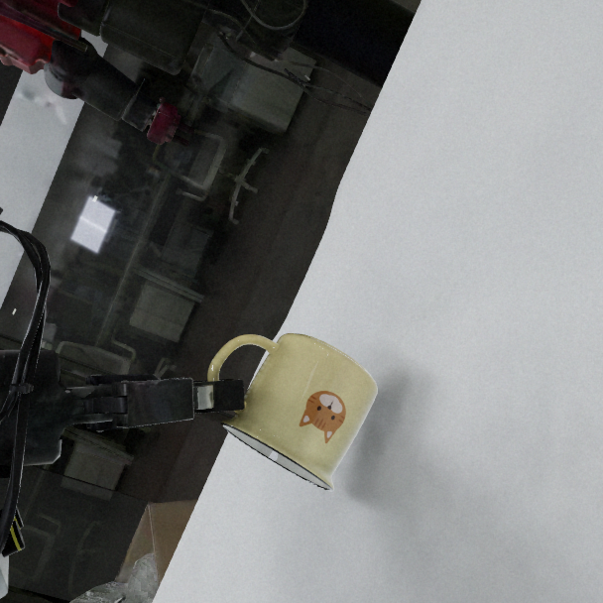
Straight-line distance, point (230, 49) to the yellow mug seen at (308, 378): 1491 millimeters.
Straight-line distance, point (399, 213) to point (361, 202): 119 millimeters.
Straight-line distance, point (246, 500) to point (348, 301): 245 millimeters.
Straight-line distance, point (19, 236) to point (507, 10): 467 millimeters.
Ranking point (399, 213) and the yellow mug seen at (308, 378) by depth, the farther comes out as point (399, 213).
